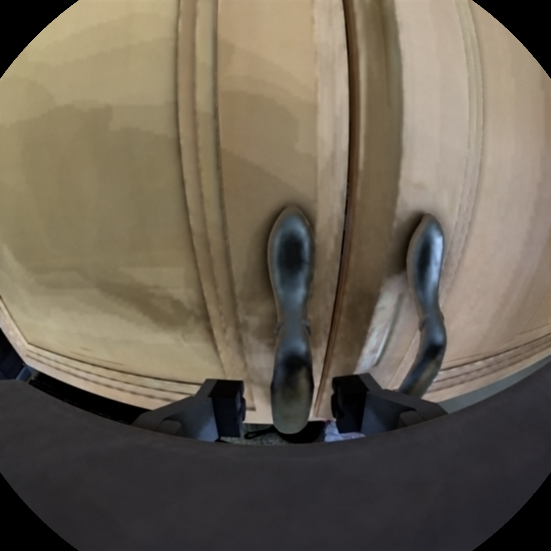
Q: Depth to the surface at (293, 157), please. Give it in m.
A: 0.062 m or so.
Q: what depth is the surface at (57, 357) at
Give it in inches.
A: It's roughly 5.5 in from the lens.
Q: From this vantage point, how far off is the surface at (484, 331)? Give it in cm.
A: 11.4 cm, roughly.
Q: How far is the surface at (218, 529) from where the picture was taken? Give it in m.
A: Around 0.016 m.
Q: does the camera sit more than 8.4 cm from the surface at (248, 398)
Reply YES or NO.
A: YES.
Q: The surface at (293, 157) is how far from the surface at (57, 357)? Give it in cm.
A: roughly 24.9 cm
